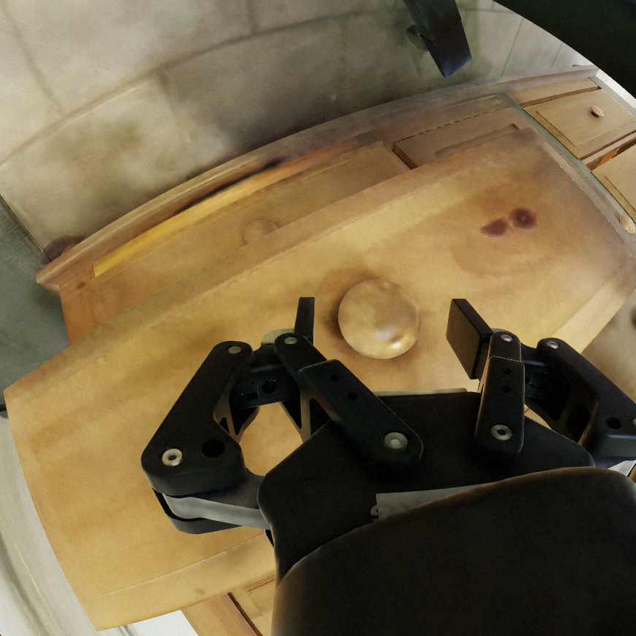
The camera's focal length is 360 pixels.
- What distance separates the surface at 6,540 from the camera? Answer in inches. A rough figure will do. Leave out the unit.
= 19
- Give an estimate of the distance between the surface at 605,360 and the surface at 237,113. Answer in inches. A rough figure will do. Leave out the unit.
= 29
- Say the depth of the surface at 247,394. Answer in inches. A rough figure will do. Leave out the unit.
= 5
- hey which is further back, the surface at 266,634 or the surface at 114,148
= surface at 114,148
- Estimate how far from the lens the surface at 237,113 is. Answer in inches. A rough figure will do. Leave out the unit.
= 21
